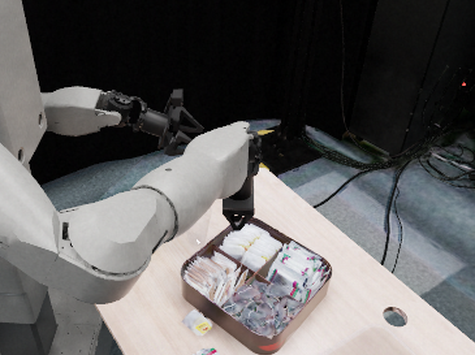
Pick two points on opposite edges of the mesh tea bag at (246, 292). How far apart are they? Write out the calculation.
Real size: about 5.1 cm
Edges: (234, 294), (259, 292)
Size in the image = sqrt((259 - 234)^2 + (294 - 292)^2) = 25 px
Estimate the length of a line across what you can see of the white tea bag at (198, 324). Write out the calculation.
Real size: about 5.6 cm
Edges: (186, 314), (207, 331)
Size in the image = sqrt((207 - 186)^2 + (331 - 314)^2) = 27 px
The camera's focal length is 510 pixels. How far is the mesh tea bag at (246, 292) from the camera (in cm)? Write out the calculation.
Distance = focal length * real size / size in the image = 510 * 5.1 / 25 = 104.0 cm
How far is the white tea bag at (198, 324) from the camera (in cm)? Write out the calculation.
Distance = focal length * real size / size in the image = 510 * 5.6 / 27 = 105.8 cm
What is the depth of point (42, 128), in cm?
104.9
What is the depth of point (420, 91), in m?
2.197
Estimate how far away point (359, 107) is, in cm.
250.2
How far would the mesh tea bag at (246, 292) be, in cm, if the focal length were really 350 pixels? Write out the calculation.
Distance = focal length * real size / size in the image = 350 * 5.1 / 25 = 71.4 cm
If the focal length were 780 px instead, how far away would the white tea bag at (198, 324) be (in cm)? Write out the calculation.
Distance = focal length * real size / size in the image = 780 * 5.6 / 27 = 161.8 cm
